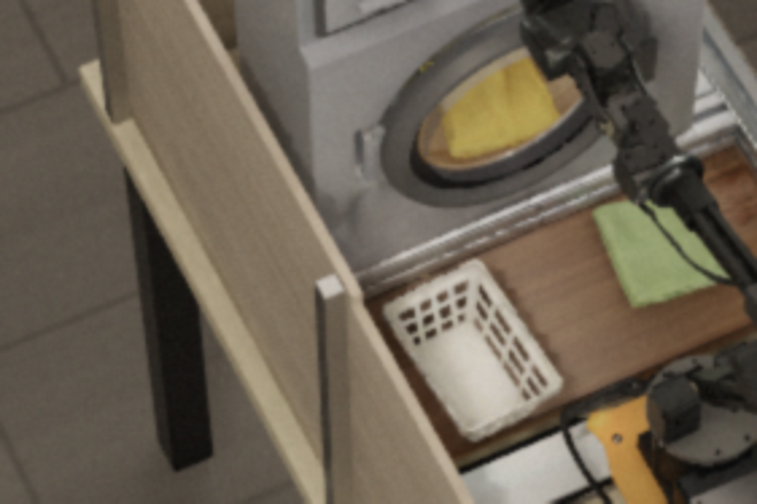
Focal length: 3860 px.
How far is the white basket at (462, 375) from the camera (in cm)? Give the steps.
Real size ≈ 10.2 cm
Edges: (425, 379), (519, 317)
Size in the image = √((519 - 425)² + (379 - 317)²) = 113 px
Distance from the camera = focal length × real size / size in the image = 3860 × 10.2 / 113 = 348.4 cm
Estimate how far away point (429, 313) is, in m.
3.427
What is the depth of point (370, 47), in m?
3.169
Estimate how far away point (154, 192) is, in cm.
371.1
